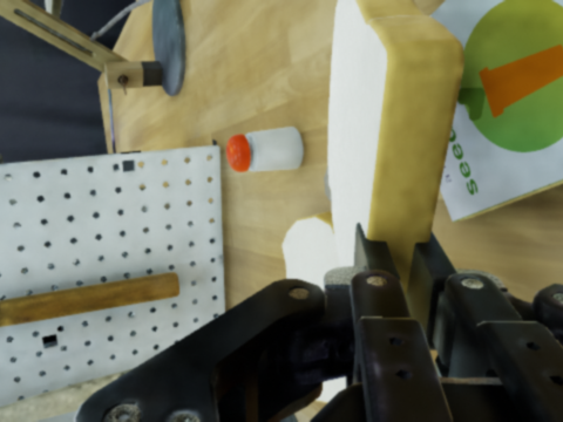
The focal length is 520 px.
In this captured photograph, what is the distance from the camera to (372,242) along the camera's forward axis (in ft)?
0.496

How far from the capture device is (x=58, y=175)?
52.7cm

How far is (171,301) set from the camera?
0.625 metres

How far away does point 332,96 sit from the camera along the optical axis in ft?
0.815

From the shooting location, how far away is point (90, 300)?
0.545m

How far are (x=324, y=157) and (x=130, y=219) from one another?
275mm

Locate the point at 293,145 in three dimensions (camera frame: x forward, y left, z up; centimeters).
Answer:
(40.9, -1.0, 5.1)

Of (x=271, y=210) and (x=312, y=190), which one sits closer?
(x=312, y=190)

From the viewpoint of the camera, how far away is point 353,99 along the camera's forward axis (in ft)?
0.589

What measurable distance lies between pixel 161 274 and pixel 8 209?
167 mm

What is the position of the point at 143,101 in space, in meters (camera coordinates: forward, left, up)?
(0.955, 0.251, 0.200)

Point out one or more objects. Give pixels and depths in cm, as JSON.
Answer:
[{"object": "hammer", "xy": [147, 290], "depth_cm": 56.9}, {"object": "lamp cable", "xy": [128, 9], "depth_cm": 66.2}, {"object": "small white bottle", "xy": [265, 157], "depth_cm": 40.2}, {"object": "desk lamp", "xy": [150, 72], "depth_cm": 73.5}]

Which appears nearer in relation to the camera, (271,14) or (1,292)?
(271,14)

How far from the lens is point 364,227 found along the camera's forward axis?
157 millimetres

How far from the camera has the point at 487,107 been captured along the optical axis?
222 mm

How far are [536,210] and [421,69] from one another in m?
0.133

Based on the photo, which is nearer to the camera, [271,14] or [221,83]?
[271,14]

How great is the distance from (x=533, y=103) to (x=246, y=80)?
0.335m
